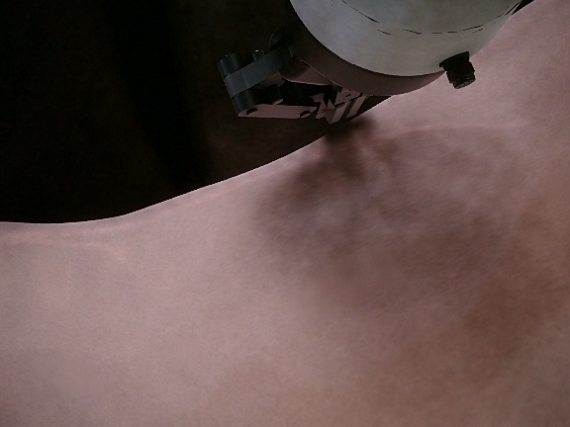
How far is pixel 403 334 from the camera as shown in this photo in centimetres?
58.0

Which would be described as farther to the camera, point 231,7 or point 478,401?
point 231,7

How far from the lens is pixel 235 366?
56.6 centimetres

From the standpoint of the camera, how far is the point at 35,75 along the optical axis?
63.8 centimetres

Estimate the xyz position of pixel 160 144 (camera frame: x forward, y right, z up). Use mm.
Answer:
(680, -62, 34)

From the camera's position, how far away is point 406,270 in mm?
595

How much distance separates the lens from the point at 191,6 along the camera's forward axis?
0.648 m

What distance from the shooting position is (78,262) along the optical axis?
60.2 centimetres

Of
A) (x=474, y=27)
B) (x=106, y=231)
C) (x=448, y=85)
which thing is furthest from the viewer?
(x=448, y=85)

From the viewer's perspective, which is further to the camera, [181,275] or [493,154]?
[493,154]

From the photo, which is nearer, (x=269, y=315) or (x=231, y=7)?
(x=269, y=315)

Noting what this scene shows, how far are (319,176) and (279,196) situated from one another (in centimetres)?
2.2

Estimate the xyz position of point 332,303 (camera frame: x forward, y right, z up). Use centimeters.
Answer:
(58.4, 2.1, -3.9)

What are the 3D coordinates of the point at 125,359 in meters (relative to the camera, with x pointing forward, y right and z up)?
(0.568, -0.067, -0.061)

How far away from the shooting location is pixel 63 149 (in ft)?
2.150

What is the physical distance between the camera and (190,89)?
0.674 metres

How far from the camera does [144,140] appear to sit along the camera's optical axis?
0.675m

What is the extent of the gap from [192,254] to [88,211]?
94 millimetres

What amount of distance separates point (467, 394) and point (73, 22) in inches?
9.87

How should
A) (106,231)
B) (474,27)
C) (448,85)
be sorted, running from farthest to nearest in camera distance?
(448,85), (106,231), (474,27)

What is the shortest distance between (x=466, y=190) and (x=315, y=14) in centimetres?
17.7

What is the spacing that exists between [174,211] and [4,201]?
8.9 centimetres

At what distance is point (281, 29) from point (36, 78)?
148mm
